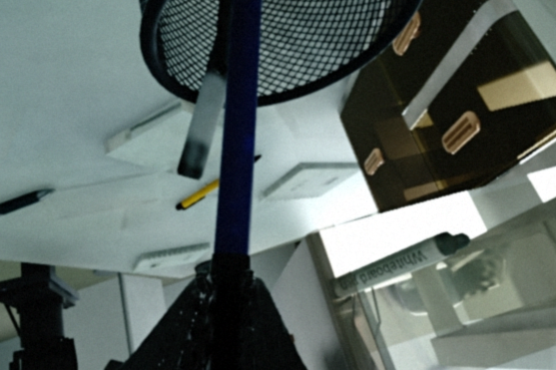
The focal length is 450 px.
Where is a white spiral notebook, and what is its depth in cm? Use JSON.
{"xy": [192, 256], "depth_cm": 74.4}
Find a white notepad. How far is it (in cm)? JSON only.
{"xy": [320, 178], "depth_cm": 55.5}
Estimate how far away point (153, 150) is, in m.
0.360
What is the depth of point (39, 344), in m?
0.664
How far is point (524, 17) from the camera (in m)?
0.191
